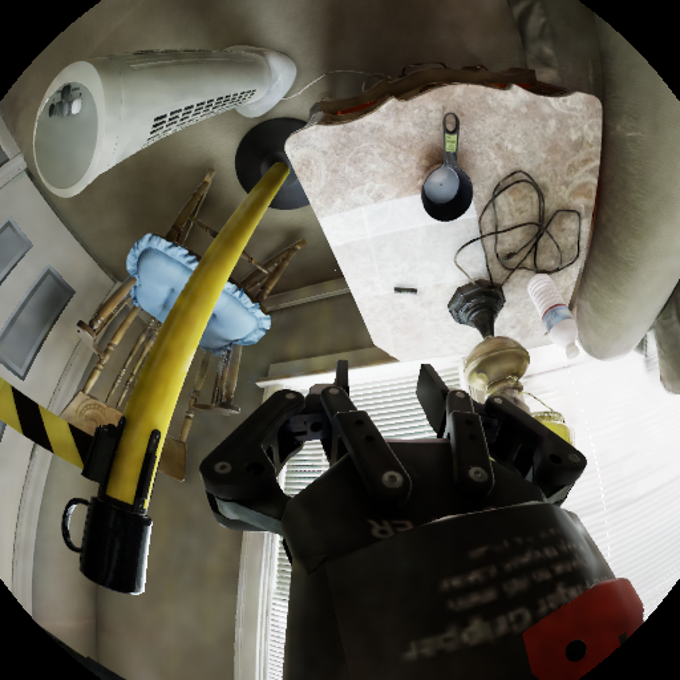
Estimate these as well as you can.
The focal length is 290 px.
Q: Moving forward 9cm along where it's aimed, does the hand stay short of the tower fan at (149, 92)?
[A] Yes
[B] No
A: A
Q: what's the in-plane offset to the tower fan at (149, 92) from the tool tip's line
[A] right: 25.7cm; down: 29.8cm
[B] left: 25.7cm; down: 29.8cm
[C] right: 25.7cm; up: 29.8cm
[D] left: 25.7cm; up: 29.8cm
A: D
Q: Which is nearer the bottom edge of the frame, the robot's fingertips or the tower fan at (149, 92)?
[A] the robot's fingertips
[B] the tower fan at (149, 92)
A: A
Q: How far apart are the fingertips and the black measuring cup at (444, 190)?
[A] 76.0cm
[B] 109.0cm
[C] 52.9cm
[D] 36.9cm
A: D
